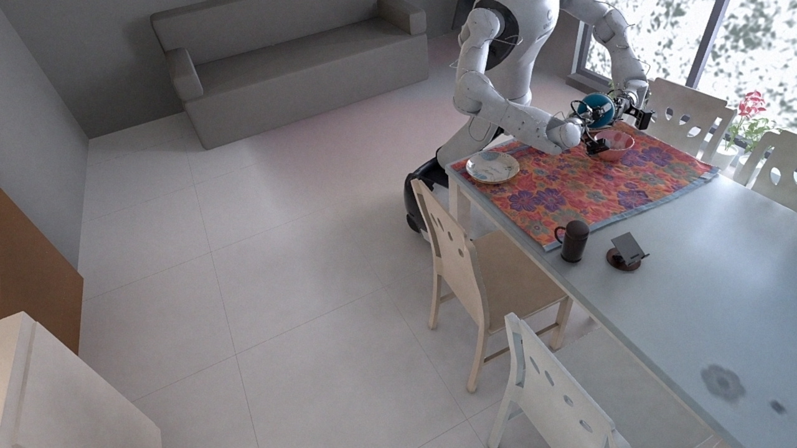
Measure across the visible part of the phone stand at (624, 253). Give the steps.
Actual size ~ 12.5 cm
Edge pixels: (611, 239), (638, 268)
Size in pixels = sqrt((638 - 611)**2 + (268 - 239)**2) = 40 px
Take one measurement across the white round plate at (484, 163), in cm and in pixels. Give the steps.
Actual size ~ 20.3 cm
Edge pixels: (465, 167), (519, 167)
Size in pixels = 519 - 465 = 54 px
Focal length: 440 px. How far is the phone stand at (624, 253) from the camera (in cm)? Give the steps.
Depth = focal length * actual size / size in pixels = 440 * 12.5 / 40 = 137.5 cm
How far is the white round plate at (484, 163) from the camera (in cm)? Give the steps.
Depth = focal length * actual size / size in pixels = 440 * 20.3 / 54 = 165.4 cm
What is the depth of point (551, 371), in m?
0.99
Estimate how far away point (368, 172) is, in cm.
309.8
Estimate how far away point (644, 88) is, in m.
1.64
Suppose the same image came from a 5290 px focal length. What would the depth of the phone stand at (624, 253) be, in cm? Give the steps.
Depth = focal length * actual size / size in pixels = 5290 * 12.5 / 40 = 1653.1 cm
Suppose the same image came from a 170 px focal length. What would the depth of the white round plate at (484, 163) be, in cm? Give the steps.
Depth = focal length * actual size / size in pixels = 170 * 20.3 / 54 = 63.9 cm
